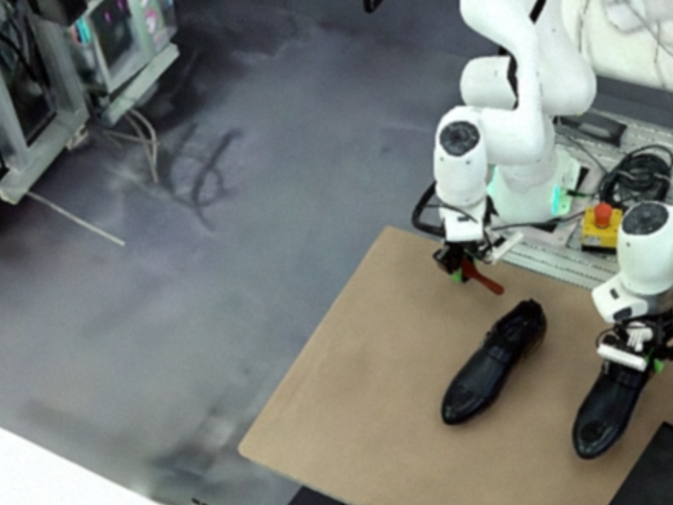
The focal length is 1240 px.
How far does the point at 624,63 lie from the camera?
2.796m

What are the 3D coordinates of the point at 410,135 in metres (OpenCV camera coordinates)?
(0.235, -0.372, 3.983)

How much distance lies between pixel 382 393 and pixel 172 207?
1.777 meters

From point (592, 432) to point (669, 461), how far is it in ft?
0.437

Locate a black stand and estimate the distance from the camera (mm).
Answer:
(672, 487), 1971 mm

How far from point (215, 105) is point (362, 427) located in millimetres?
2174

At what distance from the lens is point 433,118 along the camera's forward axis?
4.022 metres

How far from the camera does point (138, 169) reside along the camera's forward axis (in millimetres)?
4019

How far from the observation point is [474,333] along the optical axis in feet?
7.642

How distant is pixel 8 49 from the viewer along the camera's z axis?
12.401 ft

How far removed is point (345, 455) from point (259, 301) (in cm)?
145.0

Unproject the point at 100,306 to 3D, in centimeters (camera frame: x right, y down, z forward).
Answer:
(-70.0, 15.9, 365.2)

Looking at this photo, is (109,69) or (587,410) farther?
(109,69)

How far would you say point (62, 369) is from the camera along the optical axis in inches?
138.27

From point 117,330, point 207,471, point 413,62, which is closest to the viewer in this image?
point 207,471

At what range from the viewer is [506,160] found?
2180 millimetres

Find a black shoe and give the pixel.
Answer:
(523, 333)

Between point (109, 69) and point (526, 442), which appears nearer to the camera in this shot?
point (526, 442)

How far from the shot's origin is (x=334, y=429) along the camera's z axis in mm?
2222
